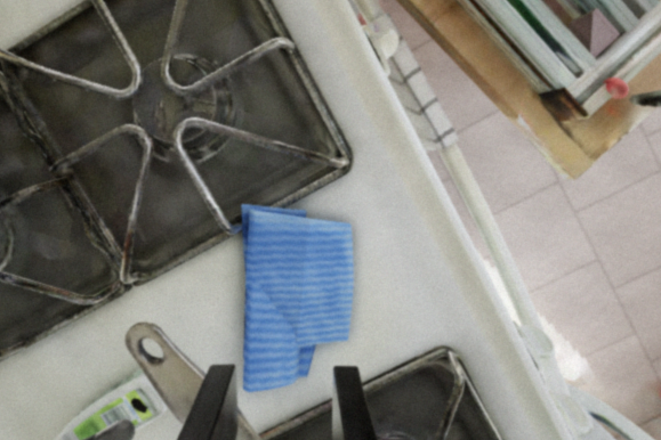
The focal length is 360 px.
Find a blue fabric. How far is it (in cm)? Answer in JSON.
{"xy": [287, 336], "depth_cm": 29.5}
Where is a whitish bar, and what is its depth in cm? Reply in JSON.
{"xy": [529, 312], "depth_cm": 44.4}
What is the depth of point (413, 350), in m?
0.314
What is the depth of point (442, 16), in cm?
38.1
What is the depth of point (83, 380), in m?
0.326
